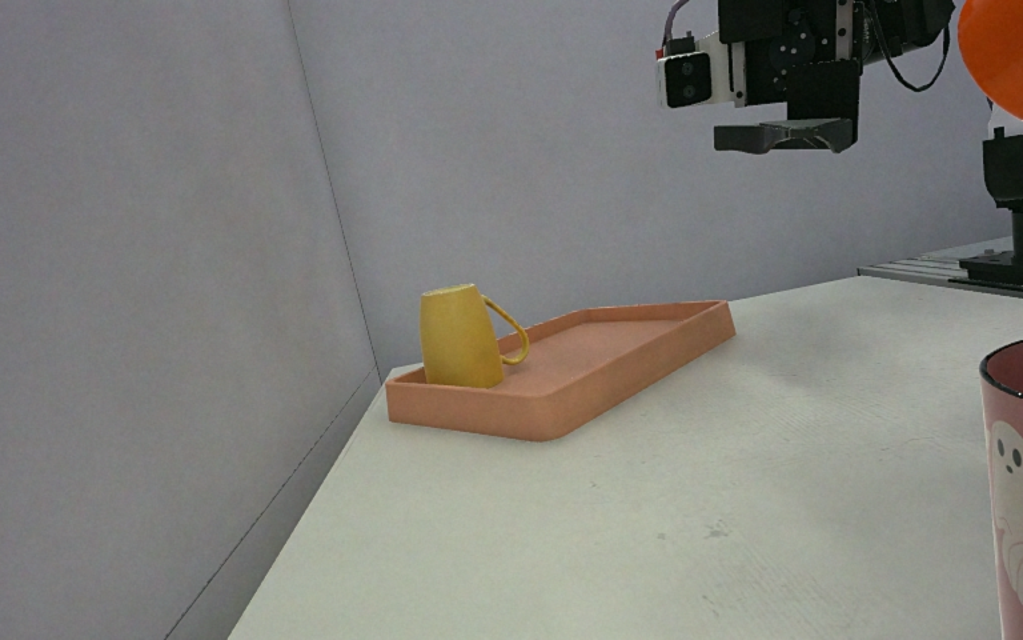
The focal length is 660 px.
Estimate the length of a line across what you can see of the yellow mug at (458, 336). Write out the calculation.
True size ≈ 11.7 cm
Endpoints: (419, 336), (527, 336)
Apparent size = 527 - 419 = 108 px
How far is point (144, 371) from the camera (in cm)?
39.1
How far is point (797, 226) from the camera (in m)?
1.026
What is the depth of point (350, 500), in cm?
49.4
